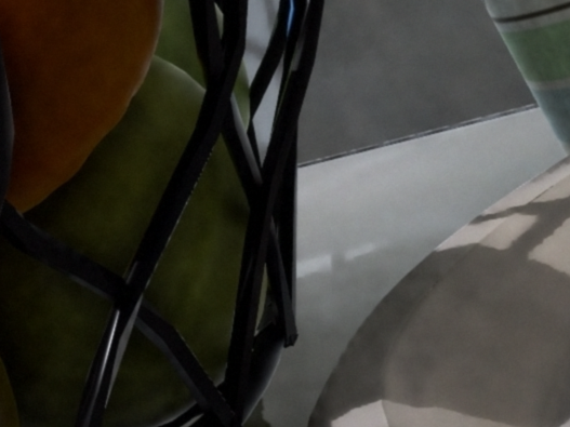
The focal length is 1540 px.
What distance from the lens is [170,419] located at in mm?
231

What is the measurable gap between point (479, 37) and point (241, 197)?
0.803 feet

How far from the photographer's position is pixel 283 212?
0.254 m

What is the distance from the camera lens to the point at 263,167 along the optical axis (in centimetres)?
22.2

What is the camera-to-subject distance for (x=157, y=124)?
219 mm

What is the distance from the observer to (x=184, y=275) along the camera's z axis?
0.217 meters

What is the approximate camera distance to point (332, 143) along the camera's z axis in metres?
0.515

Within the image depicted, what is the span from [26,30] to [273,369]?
8.0 cm

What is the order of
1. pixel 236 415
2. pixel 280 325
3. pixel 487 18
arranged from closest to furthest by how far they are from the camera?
pixel 236 415 < pixel 280 325 < pixel 487 18

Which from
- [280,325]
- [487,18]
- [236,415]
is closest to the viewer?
[236,415]

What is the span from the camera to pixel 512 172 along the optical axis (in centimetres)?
38.8

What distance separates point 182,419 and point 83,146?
2.32 inches

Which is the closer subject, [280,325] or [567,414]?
[567,414]

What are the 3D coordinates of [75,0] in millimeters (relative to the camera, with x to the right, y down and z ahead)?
(-23, -24, 174)

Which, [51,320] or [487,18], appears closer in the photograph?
[51,320]

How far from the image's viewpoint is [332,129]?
51.2 centimetres

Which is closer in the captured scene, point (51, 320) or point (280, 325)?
point (51, 320)

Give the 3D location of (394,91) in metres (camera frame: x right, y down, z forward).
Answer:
(0.035, -0.039, 0.488)

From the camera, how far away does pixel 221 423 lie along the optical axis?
0.683 feet

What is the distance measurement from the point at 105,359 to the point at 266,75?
0.115 meters

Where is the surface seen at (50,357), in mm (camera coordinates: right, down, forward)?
(-32, 20, 214)
